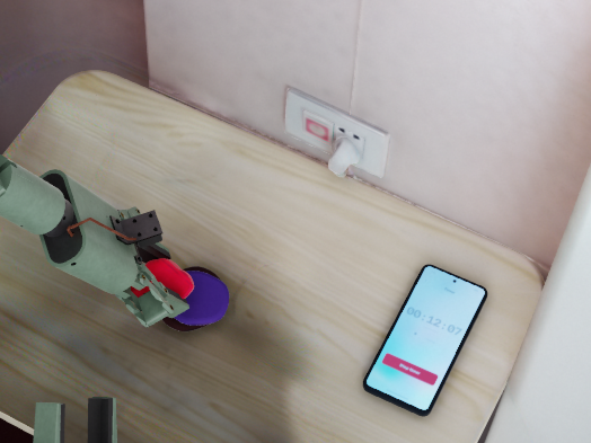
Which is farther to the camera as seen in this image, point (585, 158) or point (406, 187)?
point (406, 187)

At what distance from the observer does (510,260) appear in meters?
1.72

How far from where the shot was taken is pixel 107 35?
2.02 meters

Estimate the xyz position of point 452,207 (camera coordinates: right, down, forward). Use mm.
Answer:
(168, -14, 1725)

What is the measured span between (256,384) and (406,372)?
152 mm

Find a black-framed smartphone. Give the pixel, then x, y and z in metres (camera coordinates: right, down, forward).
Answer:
[422,333], at (0.130, 0.114, 1.658)

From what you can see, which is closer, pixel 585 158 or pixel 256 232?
pixel 585 158

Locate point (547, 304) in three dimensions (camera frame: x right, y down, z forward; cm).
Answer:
(23.8, 7.9, 153.0)

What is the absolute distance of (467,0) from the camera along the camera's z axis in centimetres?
147.4

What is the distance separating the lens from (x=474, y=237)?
1.73m

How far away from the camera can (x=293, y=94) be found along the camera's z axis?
1705 mm

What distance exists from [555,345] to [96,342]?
46.4 cm

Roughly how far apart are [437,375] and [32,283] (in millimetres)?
431

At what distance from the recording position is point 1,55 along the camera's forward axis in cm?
222.3

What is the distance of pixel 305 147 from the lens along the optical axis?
5.836 feet

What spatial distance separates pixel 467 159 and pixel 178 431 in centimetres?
40.1

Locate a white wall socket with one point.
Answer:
[311, 121]

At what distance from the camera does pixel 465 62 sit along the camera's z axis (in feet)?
5.05
